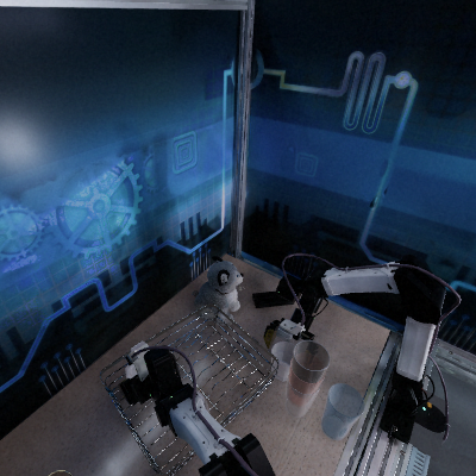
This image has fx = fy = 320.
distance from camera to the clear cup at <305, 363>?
0.817 m
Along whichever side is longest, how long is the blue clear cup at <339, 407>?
0.143 m
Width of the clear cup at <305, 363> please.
0.091 m
